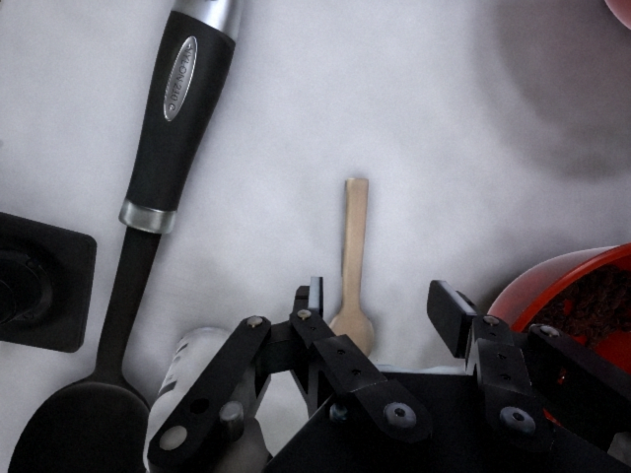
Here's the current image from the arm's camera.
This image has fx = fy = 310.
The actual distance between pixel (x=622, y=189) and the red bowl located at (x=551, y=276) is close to 0.10 metres.
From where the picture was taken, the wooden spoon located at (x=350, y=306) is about 0.20 metres away.
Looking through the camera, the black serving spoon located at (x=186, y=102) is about 0.14 metres away.
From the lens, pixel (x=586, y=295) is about 0.21 metres away.
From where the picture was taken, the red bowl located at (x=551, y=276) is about 0.16 metres away.
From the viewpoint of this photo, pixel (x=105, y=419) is 0.21 metres away.
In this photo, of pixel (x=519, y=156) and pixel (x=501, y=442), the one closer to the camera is pixel (x=501, y=442).
